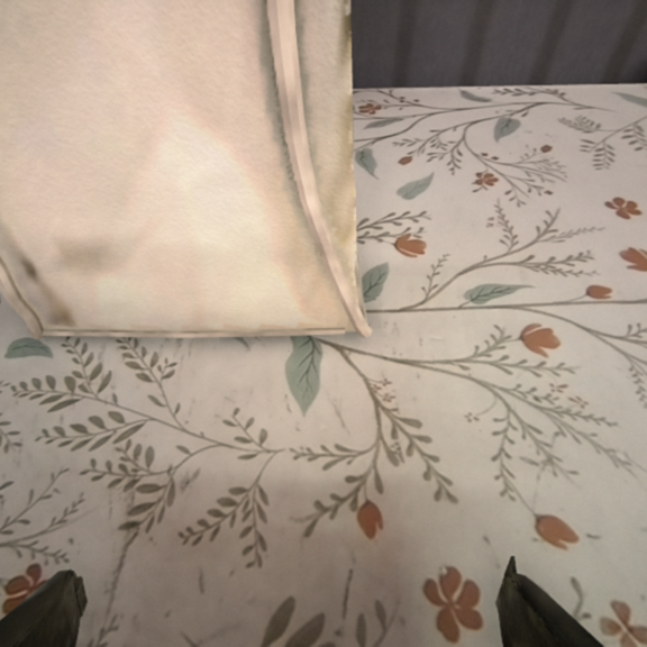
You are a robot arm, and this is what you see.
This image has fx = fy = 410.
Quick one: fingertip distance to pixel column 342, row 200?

approximately 10.3 centimeters

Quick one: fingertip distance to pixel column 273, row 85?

approximately 11.9 centimeters

